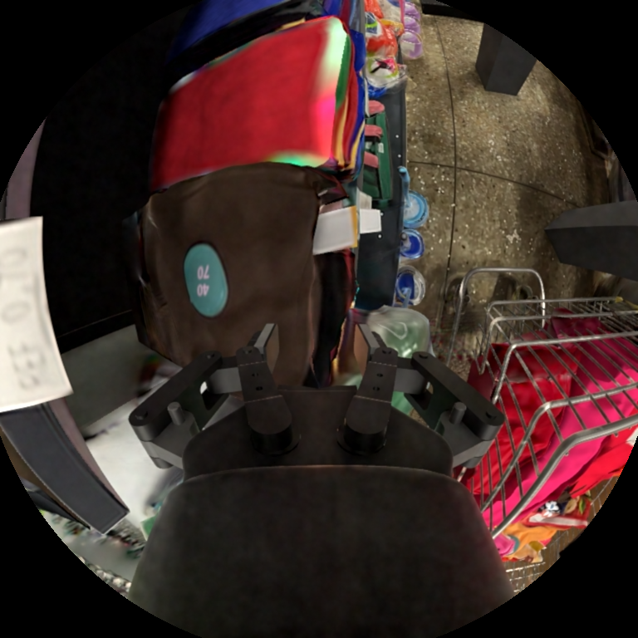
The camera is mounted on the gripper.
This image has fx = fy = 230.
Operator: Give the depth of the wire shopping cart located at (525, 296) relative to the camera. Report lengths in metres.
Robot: 0.541 m
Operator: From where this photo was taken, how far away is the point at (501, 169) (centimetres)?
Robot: 50.9 cm
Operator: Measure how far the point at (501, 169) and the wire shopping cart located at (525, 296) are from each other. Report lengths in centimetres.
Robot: 44.3 cm
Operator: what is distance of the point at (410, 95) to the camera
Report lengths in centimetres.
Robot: 53.1 cm
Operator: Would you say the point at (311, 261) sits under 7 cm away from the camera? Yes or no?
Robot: no
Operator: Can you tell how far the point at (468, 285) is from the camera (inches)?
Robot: 27.1 in
